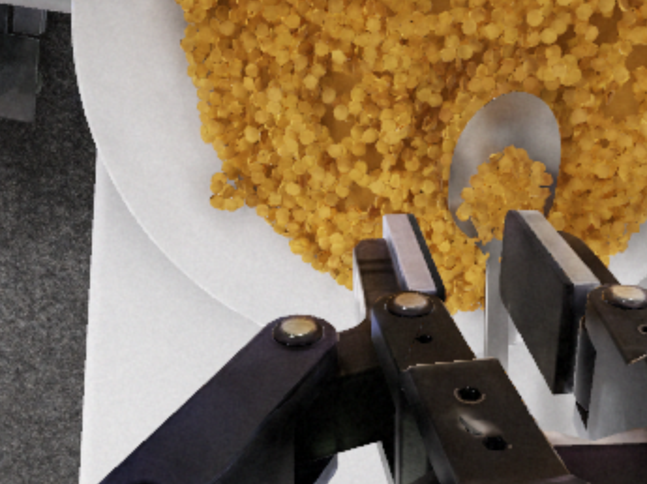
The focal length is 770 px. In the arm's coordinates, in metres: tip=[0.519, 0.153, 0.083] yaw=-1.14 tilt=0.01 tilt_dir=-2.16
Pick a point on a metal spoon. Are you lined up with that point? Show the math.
Metal spoon: at (514, 113)
Going straight down, the gripper lands at: (416, 170)
Offset right in the image ≈ 0.026 m
Offset up in the image ≈ 0.017 m
Image right, in the arm's axes = (cos(yaw), sin(yaw)) = (cos(-1.14), sin(-1.14)) = (0.418, -0.909)
Image up, in the arm's axes = (-sin(yaw), cos(yaw)) = (0.909, 0.418)
Move = offset right × image right + offset up × image up = 0.026 × (0.418, -0.909) + 0.017 × (0.909, 0.418) = (0.026, -0.017) m
Goal = tip + move = (0.519, 0.153) + (0.026, -0.017) = (0.545, 0.136) m
Distance to move = √(0.026² + (-0.017)²) = 0.031 m
Lined up (within 0.02 m)? 0.031 ≥ 0.02, so no
